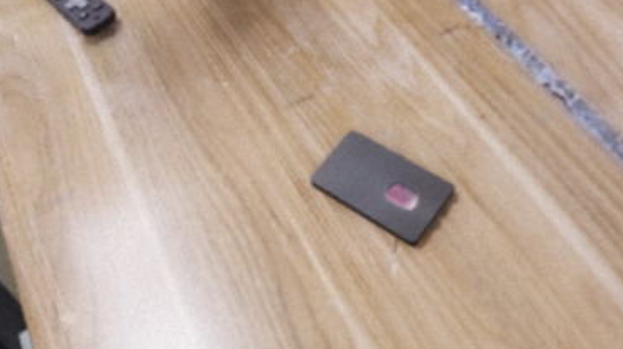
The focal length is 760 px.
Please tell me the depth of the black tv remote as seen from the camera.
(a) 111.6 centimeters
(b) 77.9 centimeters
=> (b)
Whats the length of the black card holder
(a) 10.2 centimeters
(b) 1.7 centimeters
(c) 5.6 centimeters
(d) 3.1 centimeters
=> (a)
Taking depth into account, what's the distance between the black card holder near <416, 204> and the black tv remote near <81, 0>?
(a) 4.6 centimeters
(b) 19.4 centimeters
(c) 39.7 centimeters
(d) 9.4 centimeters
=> (c)
